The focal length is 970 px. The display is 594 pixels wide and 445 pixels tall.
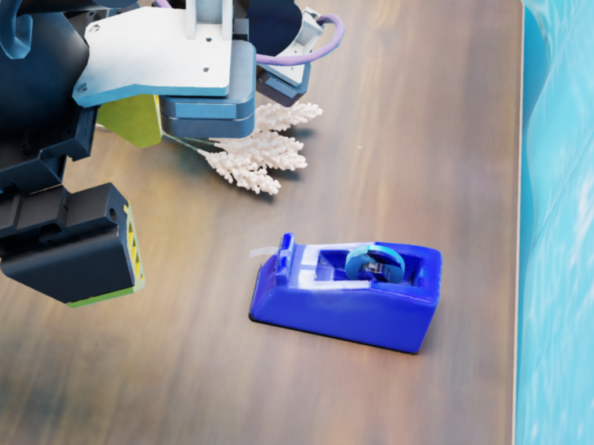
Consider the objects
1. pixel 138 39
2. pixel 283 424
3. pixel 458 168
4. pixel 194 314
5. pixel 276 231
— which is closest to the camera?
pixel 138 39

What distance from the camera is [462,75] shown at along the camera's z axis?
1.014 metres

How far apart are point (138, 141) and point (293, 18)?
18.1cm

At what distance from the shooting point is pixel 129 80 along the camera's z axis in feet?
1.348

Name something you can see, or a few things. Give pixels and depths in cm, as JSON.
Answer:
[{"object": "blue tape dispenser", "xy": [394, 315], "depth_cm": 75.0}]

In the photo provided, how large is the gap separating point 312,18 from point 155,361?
300 millimetres

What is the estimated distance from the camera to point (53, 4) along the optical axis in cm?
34.4

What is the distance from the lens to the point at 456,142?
0.949 meters

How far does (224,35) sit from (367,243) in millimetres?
366

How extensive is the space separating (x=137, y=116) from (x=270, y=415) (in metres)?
0.300

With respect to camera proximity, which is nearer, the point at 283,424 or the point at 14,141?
the point at 14,141

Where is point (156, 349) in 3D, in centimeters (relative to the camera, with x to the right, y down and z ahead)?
(-11.0, 9.9, 76.0)

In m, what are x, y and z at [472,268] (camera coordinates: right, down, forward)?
(0.154, 0.041, 0.852)

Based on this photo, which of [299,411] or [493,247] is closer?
[299,411]

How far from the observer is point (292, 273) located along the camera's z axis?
76.3 centimetres

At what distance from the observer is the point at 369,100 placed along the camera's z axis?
38.22 inches

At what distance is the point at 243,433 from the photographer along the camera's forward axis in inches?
28.54

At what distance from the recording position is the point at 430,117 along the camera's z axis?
0.966 m
